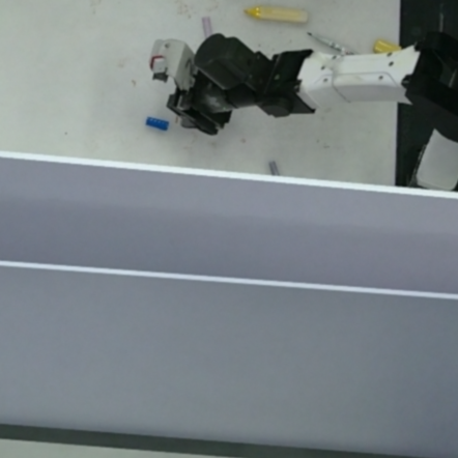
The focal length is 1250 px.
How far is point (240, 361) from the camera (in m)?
1.308
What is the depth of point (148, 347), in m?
1.283
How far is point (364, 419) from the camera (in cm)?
158.1
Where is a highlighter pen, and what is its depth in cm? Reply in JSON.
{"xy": [288, 13], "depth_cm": 202.9}
